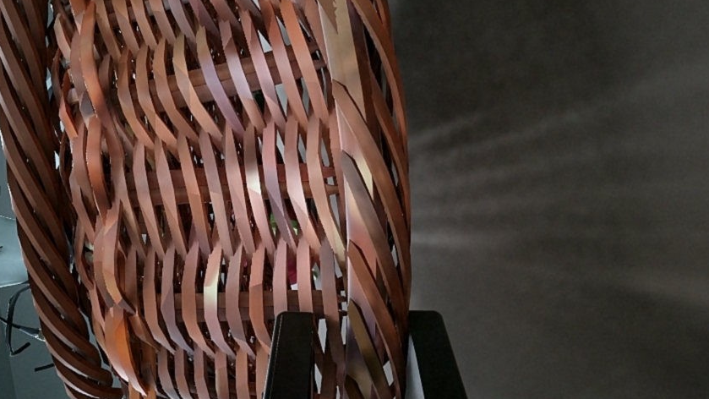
Which is farther away in this picture, the brown wicker basket at x=111, y=15 or the spot at x=422, y=377? Reply in plain English. -> Ranking the brown wicker basket at x=111, y=15 and the spot at x=422, y=377 by depth, the farther comes out as the brown wicker basket at x=111, y=15.
what is distance of the spot at x=193, y=109 to the camera
(in metres) Round it. Reply in plain English. -> The spot at x=193, y=109 is at a depth of 0.12 m.
What's farther from the viewpoint: the spot at x=266, y=44 or the spot at x=646, y=285? Reply in plain English. -> Between the spot at x=266, y=44 and the spot at x=646, y=285, the object deeper in the scene is the spot at x=266, y=44.
